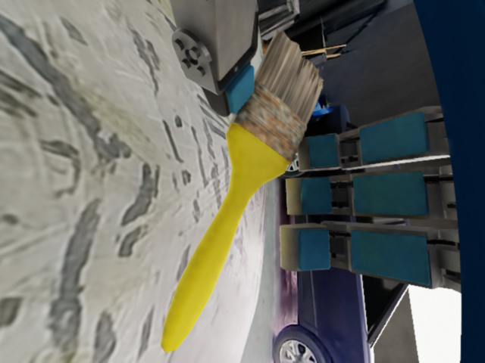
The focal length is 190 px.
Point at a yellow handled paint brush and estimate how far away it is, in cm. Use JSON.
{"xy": [256, 128], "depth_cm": 11.7}
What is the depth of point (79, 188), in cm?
14.0
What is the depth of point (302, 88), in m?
0.135
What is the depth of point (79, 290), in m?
0.136
